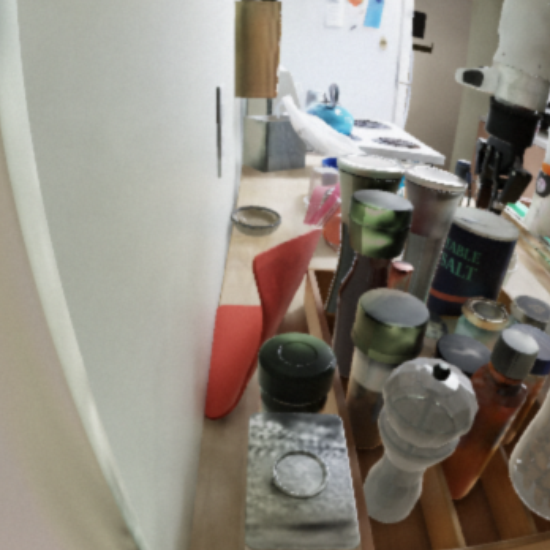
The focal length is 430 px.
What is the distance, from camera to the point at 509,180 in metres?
0.509

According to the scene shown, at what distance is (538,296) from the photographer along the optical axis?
60.8cm

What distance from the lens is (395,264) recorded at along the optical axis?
1.007 feet

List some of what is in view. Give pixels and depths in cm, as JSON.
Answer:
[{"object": "small glass dish", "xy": [258, 217], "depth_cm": 76.0}, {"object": "grey box", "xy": [271, 146], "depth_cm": 103.2}, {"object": "clear mill", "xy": [405, 425], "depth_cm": 21.3}, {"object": "red curved sheet", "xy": [234, 359], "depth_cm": 43.0}, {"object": "tin", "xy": [312, 539], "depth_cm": 16.4}]

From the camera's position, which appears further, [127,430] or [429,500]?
[429,500]

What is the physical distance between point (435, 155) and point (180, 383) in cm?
146.4

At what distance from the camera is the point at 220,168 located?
50.0cm

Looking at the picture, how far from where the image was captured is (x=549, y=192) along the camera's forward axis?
842 millimetres

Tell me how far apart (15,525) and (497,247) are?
44.9cm

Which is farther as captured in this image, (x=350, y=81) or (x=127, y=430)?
(x=350, y=81)

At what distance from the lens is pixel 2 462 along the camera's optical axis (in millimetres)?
96

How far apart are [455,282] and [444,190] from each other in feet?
0.379

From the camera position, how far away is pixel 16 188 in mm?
62

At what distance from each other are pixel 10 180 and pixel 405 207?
302 mm

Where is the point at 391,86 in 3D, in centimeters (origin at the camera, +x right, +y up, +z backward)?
(65.4, 108.8, -222.9)

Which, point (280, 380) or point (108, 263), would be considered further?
point (280, 380)

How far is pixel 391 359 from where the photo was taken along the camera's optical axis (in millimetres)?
269

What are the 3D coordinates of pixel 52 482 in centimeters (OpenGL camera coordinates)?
(-6.4, -5.8, -10.1)
